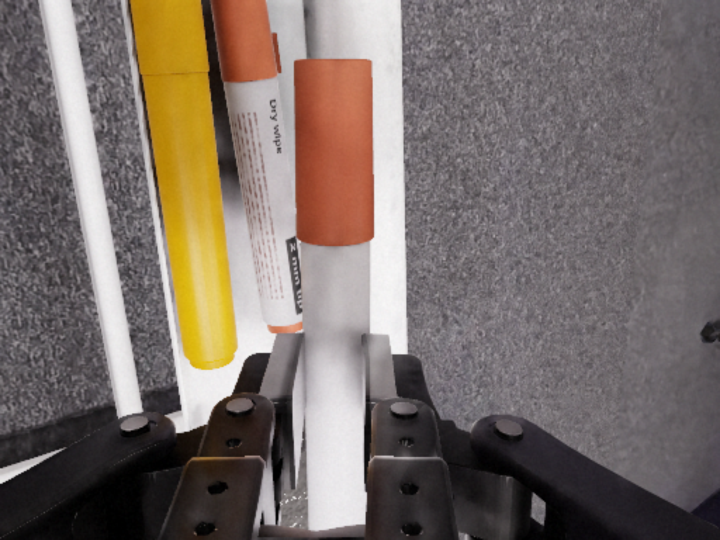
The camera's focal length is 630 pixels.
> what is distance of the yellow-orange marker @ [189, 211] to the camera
205 mm
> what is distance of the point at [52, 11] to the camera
705 mm
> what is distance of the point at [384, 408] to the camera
120 mm
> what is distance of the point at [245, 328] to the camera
249 mm
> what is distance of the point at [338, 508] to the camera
171 mm
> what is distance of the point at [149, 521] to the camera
113 mm
